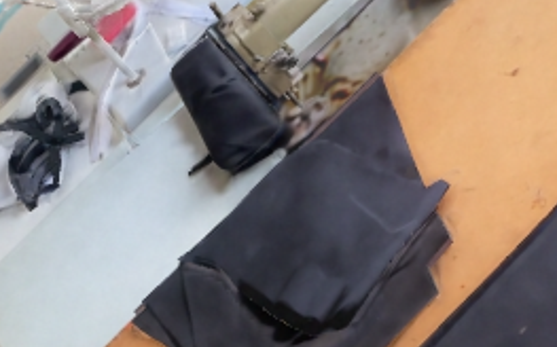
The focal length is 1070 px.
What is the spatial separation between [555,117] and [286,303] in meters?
0.35

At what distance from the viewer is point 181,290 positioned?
1310 millimetres

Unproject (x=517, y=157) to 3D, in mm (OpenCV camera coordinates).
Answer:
(256, -18, 1156)

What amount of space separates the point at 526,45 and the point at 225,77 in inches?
23.21

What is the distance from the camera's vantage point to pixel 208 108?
167.7 centimetres

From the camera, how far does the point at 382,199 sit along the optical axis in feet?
3.98

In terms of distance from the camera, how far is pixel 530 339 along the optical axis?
40.44 inches

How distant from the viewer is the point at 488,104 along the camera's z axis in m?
1.22

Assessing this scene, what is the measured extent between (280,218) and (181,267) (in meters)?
0.15

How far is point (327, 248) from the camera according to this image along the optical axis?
1201 mm

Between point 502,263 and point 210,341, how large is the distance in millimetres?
352

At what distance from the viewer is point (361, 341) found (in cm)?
112.2

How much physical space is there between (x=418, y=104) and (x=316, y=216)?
18.5 cm

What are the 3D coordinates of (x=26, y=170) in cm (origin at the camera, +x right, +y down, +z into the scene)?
(-46.5, -0.6, 195.9)

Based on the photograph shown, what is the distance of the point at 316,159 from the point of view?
4.277ft

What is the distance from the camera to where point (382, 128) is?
1282mm

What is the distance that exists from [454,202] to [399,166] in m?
0.09

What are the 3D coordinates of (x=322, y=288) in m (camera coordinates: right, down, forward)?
(0.047, 0.123, 1.161)
